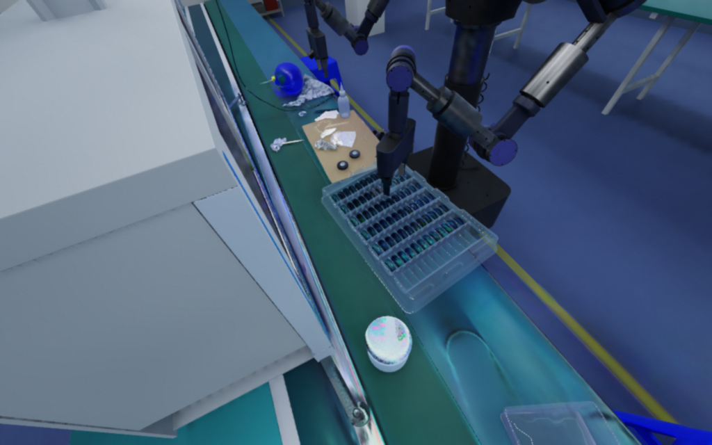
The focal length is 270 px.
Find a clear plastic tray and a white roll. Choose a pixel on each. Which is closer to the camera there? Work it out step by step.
Clear plastic tray: pixel (452, 252), depth ≈ 74.6 cm
White roll: pixel (390, 338), depth ≈ 56.1 cm
Compare the depths: 56.1 < 74.6
Closer: white roll
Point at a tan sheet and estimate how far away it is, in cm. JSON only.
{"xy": [355, 123], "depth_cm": 120.8}
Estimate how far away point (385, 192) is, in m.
0.79
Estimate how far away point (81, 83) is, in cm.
31.3
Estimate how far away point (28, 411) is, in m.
0.31
